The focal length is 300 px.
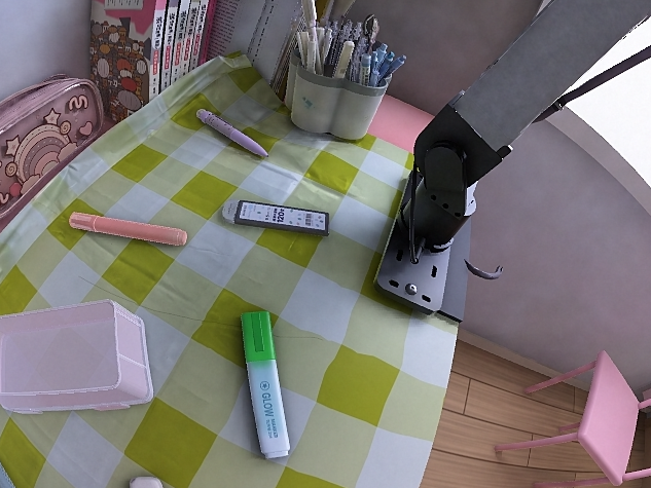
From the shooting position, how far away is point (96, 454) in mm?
133

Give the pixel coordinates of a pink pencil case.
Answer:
(27, 123)

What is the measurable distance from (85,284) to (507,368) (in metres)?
1.44

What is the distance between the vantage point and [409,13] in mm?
422

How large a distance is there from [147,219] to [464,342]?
1.22m

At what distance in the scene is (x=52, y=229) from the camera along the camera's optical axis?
0.22 meters

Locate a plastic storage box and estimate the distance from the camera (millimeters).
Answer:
(39, 371), 119 millimeters

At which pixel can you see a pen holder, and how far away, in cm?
[306, 100], 35.5 cm

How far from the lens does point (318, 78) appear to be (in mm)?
325

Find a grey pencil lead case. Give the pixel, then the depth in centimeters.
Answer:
(295,224), 29.4 centimeters

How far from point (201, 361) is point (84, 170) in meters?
0.27

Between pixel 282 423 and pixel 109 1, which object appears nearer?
pixel 282 423

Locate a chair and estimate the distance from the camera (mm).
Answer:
(612, 396), 572 mm

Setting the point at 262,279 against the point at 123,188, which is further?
the point at 123,188

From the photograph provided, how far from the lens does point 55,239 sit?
21.9 cm

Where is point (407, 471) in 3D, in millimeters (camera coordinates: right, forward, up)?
(66, 182, -181)

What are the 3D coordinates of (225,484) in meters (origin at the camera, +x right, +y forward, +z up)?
(-0.070, 0.152, -0.169)

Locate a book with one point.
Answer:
(195, 48)

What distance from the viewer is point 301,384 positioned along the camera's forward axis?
0.21m

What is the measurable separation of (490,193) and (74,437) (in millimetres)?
816

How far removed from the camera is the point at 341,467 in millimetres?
177

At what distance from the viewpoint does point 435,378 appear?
0.771 ft

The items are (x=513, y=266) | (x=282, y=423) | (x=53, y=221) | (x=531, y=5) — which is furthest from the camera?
(x=513, y=266)
